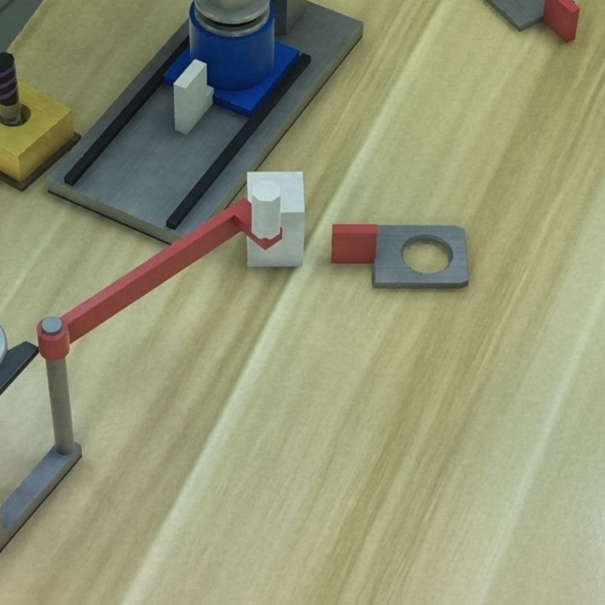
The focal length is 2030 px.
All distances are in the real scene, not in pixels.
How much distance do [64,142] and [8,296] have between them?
0.384 feet

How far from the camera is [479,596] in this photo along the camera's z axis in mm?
1007

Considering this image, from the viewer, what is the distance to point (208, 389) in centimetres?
108.6

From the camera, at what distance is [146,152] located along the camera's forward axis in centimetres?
118.1

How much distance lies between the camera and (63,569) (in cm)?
101.1

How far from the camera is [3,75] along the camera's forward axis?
3.758 ft

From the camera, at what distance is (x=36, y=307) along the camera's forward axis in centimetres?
112.0

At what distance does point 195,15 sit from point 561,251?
0.253m

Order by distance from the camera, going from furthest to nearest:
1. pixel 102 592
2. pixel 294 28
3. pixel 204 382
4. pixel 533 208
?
pixel 294 28
pixel 533 208
pixel 204 382
pixel 102 592

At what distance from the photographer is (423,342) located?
43.73 inches

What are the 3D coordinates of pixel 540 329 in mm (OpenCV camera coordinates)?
(131, 15, 1118)

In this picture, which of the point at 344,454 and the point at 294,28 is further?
the point at 294,28

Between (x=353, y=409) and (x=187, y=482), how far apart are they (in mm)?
99

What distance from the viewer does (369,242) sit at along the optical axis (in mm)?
1132

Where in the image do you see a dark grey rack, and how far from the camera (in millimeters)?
[13, 515], 1018 millimeters

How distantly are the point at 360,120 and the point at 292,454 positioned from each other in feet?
0.823

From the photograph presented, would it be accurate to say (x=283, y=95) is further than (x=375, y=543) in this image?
Yes

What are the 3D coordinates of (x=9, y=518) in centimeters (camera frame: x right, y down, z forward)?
(-14.6, 10.8, 101.7)
